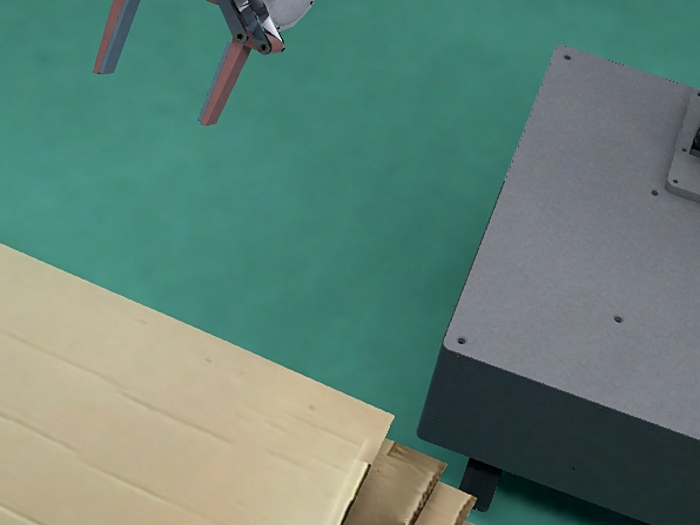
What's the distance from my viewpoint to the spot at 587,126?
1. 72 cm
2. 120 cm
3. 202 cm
3. 202 cm
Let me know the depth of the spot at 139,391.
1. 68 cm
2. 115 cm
2. 115 cm
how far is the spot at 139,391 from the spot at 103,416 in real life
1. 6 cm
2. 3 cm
2. 3 cm
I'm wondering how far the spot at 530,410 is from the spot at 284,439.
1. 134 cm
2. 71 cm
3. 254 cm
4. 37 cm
2. 71 cm
